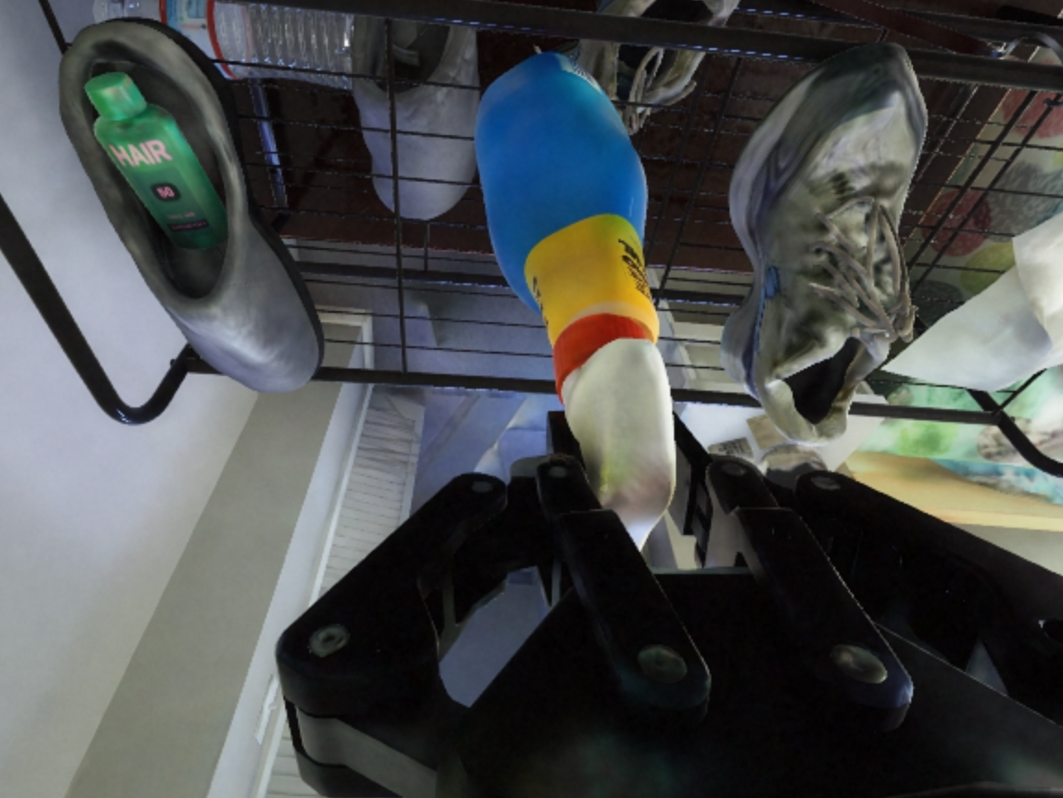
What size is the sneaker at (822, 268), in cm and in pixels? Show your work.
Physical size ≈ 25.4 cm
Edges: (811, 446), (836, 55)
Size in pixels = √((836 - 811)² + (446 - 55)²) = 392 px
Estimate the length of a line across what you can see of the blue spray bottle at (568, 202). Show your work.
Physical size ≈ 7.0 cm
Edges: (487, 217), (645, 189)
Size in pixels = √((645 - 487)² + (217 - 189)²) = 160 px
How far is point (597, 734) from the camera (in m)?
0.065
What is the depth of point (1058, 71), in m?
0.308
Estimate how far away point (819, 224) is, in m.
0.321
